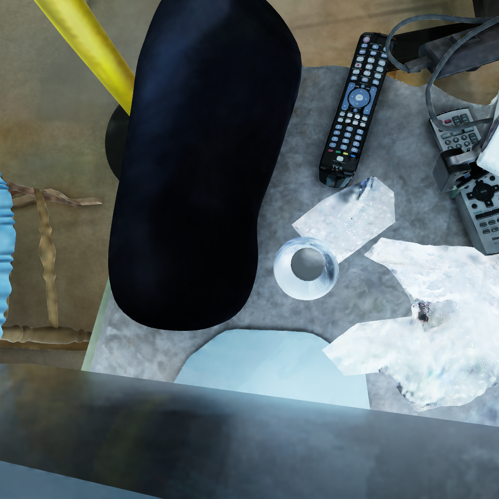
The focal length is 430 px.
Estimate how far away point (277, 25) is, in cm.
47.1
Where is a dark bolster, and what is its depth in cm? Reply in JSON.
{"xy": [196, 108], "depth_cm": 44.1}
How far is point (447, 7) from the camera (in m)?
1.163
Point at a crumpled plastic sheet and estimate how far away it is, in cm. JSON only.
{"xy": [453, 359], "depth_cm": 50.0}
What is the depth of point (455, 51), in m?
0.386
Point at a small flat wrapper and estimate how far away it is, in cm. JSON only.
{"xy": [371, 211], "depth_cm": 55.5}
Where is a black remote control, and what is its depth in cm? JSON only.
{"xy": [340, 154], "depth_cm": 55.0}
